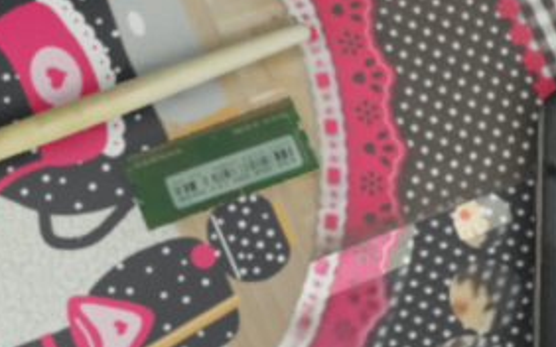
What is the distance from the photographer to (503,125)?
1371 millimetres

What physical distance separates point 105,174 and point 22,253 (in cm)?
4.4

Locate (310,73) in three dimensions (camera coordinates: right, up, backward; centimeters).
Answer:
(1.2, 3.8, -137.1)

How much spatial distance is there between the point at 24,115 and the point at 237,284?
0.339 feet

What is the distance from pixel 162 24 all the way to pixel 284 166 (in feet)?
0.24

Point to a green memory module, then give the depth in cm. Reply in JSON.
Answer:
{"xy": [182, 166], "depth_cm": 135.6}

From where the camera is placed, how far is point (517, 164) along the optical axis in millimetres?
1367

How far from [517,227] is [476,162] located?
3.0cm

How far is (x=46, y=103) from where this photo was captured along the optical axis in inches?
53.58

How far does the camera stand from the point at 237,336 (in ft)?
4.41

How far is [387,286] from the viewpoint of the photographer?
1.35 metres

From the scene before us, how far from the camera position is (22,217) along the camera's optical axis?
1349 millimetres

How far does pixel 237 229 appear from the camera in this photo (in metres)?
1.35

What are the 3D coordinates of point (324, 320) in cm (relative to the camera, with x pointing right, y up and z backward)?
(1.7, -5.5, -134.7)

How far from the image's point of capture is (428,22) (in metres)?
1.38
